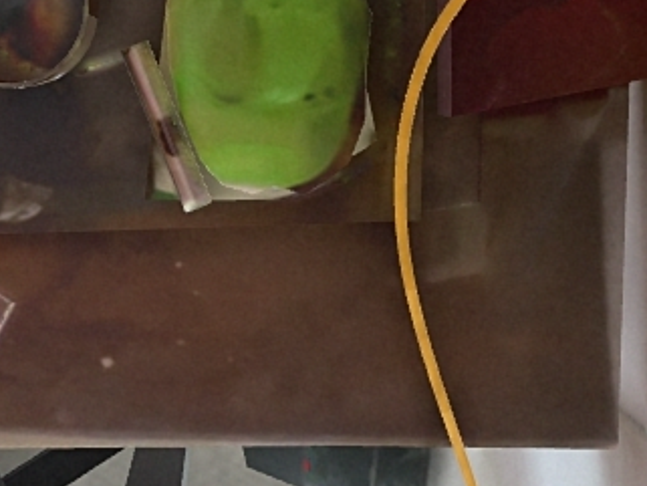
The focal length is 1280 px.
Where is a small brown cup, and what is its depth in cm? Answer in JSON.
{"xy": [47, 3], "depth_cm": 33.4}
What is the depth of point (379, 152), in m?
0.356
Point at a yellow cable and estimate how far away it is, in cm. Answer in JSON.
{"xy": [406, 117], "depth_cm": 32.6}
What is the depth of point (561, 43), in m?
0.343
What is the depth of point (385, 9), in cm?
34.9
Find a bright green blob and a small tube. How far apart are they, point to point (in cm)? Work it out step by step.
Bright green blob: pixel (285, 89), depth ≈ 34.1 cm
Small tube: pixel (180, 148), depth ≈ 34.6 cm
Offset in the image plane ≈ 3.2 cm
Depth offset = 34.6 - 34.1 = 0.5 cm
Distance = √(offset in the image plane² + depth offset²) = √(3.2² + 0.5²) = 3.2 cm
